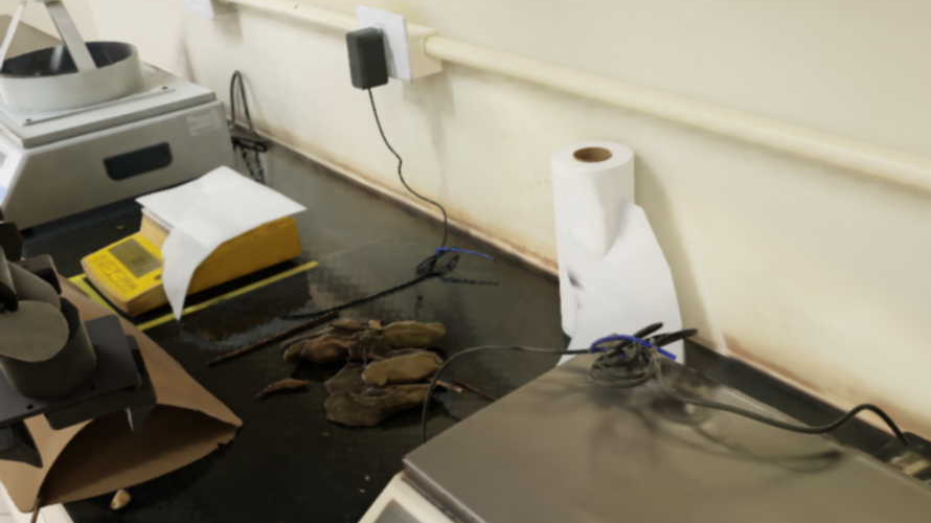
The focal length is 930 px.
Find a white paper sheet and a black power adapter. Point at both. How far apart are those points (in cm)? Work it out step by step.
White paper sheet: pixel (217, 211), depth ~ 113.5 cm
Black power adapter: pixel (365, 71), depth ~ 110.6 cm
Gap across the image ~ 24.8 cm
Depth gap = 113.5 - 110.6 = 2.9 cm
Distance = sqrt(gap across the image**2 + depth gap**2) = sqrt(24.8**2 + 2.9**2) = 25.0 cm
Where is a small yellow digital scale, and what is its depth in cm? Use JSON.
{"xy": [125, 281], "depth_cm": 109.1}
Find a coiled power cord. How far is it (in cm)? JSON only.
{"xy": [654, 343], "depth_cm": 71.0}
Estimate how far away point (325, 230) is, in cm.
126.4
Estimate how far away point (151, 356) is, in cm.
91.1
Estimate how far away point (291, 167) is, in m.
1.487
